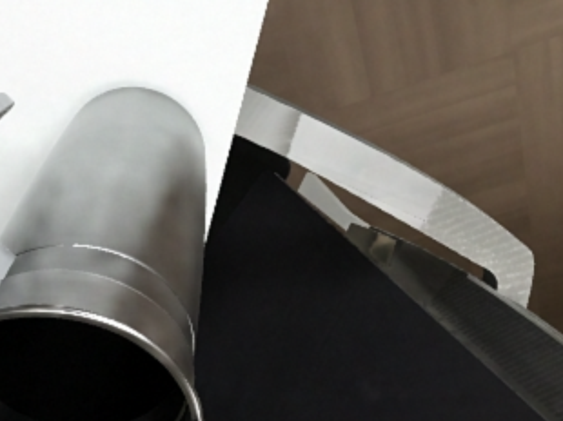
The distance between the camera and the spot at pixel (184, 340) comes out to 157 millimetres.
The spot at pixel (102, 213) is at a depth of 173 millimetres.
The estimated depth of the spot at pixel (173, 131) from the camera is 274 millimetres.
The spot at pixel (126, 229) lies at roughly 170 millimetres from the camera.
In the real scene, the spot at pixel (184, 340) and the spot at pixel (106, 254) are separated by 35 millimetres, point to point.
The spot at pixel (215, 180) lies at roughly 361 millimetres from the camera.
